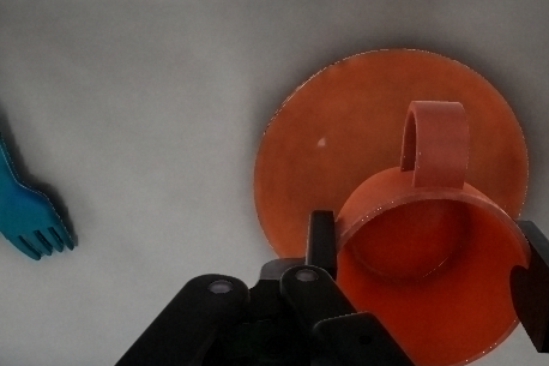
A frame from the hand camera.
does the tool need to go right to center on the blue toy fork at <16, 208> No
What is the depth gap between the gripper fingertips and the blue toy fork at <16, 208>, along the approach direction only? ~3.7 cm
